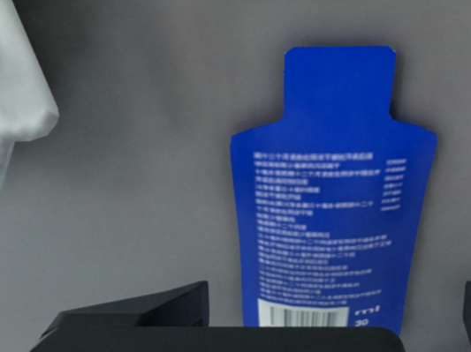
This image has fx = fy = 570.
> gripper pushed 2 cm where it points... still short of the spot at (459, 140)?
No.
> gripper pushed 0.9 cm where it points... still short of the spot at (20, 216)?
Yes.
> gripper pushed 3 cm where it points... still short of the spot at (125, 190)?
No.
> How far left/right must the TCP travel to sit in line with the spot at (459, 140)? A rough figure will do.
4 cm right.
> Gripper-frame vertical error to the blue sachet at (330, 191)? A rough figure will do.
4 cm up.
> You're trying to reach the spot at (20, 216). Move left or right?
Left.
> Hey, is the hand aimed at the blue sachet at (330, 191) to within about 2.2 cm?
No.
